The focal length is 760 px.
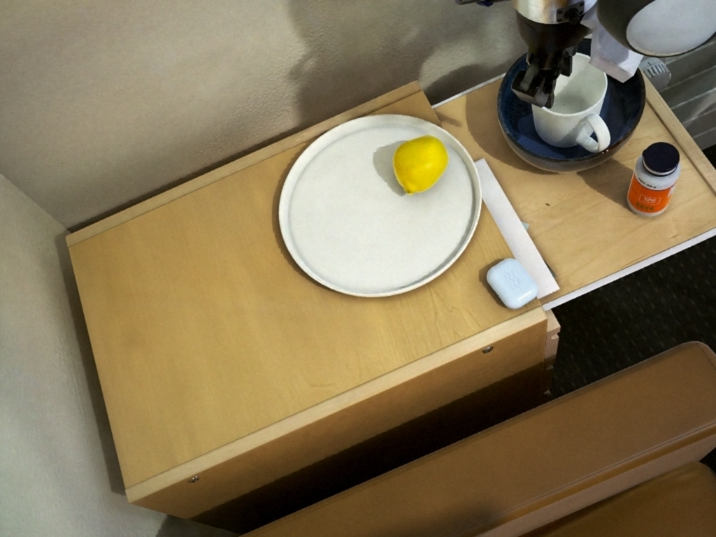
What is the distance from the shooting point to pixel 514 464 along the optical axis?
871mm

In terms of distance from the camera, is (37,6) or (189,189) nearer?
(37,6)

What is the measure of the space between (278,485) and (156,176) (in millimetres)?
509

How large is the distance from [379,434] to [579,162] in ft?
1.475

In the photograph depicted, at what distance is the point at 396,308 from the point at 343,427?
0.168 meters

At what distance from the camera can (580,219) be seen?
978 mm

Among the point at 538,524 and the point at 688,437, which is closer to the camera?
the point at 688,437

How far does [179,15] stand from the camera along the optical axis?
0.956 meters

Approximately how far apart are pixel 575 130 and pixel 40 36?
662mm

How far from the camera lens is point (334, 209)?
100.2 cm

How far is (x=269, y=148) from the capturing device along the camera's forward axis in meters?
1.067

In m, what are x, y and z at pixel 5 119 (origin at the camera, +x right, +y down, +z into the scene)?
(-0.459, -0.194, 0.992)

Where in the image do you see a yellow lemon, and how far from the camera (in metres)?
(430, 152), 0.940 metres

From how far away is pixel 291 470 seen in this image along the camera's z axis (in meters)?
1.042

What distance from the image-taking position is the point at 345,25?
1.073 m

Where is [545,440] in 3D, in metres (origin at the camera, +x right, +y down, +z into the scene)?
(0.215, 0.198, 0.874)

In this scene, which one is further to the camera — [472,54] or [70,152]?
[472,54]

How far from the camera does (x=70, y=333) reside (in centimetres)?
106.2
